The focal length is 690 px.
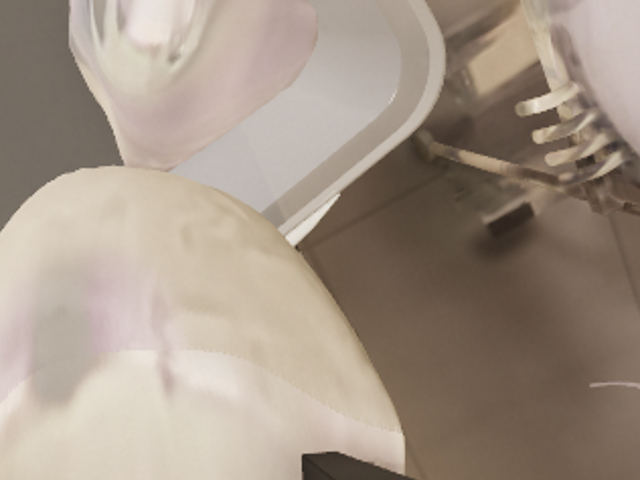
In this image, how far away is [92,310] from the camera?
0.114m

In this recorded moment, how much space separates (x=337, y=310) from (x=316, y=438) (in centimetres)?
3.2

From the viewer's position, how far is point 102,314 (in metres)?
0.114

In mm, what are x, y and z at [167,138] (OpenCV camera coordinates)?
(-60, -39, 265)

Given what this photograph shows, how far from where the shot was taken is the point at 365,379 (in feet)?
0.443

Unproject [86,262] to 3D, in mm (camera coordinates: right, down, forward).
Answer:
(-42, 4, 120)

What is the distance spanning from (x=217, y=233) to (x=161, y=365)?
0.115 ft

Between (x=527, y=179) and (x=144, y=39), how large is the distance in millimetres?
769

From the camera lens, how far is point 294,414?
121mm

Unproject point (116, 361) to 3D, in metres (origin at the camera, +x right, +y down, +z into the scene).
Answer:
(-0.034, 0.020, 0.111)

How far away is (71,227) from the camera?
125 mm

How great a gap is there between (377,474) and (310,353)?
0.030 meters

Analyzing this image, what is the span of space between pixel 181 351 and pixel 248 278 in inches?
0.96

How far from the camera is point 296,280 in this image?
0.472ft

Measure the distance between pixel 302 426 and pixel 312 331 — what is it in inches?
0.82

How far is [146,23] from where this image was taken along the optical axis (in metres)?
0.242

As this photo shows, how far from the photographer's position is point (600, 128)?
28.34 inches

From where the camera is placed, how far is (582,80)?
698mm
